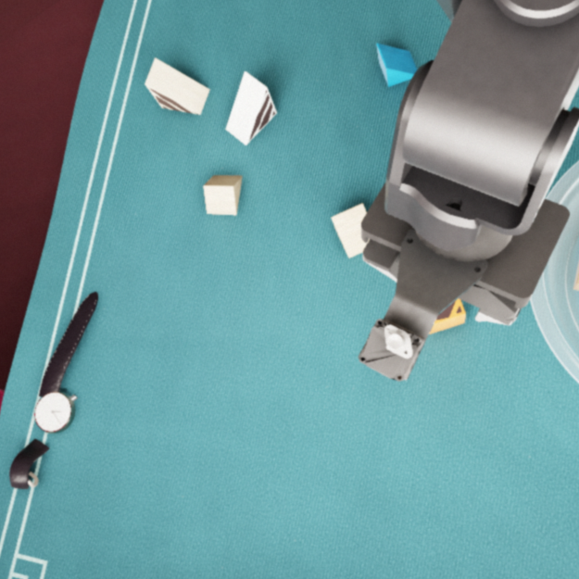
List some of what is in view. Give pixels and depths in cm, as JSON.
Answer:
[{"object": "plain wood triangle block", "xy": [228, 188], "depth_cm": 58.3}, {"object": "blue triangle block", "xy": [401, 67], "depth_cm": 58.8}, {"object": "wristwatch", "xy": [49, 412], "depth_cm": 56.6}]

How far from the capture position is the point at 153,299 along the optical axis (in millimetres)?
585

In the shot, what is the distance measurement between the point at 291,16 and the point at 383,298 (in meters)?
0.291

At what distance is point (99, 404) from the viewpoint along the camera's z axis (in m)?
0.566

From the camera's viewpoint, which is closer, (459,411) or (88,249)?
(459,411)

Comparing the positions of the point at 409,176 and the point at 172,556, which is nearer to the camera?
the point at 409,176

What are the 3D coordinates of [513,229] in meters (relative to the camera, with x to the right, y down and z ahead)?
(0.107, -0.029, 0.327)

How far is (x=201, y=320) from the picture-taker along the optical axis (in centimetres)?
57.1

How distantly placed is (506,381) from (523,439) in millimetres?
43

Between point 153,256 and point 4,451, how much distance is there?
0.206m

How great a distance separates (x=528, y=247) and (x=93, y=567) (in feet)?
1.309

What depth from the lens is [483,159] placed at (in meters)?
0.299

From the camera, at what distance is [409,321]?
0.367 m

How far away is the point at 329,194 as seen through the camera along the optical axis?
22.92 inches

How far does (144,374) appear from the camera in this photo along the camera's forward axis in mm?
566

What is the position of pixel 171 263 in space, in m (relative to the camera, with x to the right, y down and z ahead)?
(-0.102, -0.022, 0.592)

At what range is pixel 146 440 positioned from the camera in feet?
1.802
